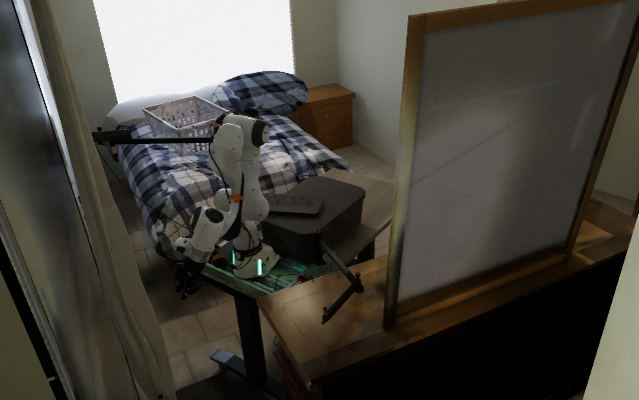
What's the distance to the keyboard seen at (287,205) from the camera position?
The keyboard seen at (287,205) sits about 245 centimetres away.
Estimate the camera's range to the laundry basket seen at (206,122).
Looks like 353 centimetres.
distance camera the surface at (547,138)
171 centimetres or so.
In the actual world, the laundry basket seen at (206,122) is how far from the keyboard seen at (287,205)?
Roughly 136 centimetres.
